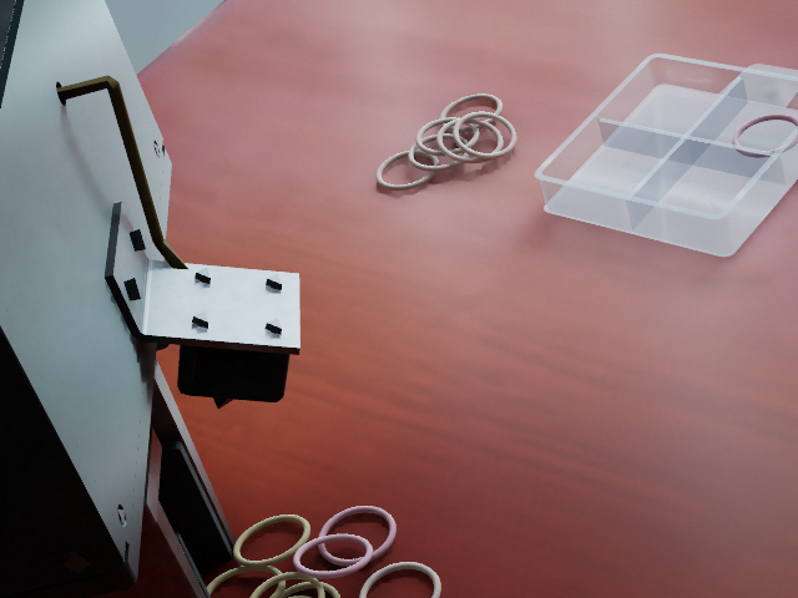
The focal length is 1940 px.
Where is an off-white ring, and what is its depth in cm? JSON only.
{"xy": [509, 148], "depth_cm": 60.2}
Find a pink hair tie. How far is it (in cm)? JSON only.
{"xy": [339, 573], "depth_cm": 47.0}
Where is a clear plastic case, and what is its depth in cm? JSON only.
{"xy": [619, 170], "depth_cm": 57.9}
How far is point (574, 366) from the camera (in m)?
0.52
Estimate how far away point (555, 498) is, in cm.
48.2
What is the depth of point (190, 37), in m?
0.72
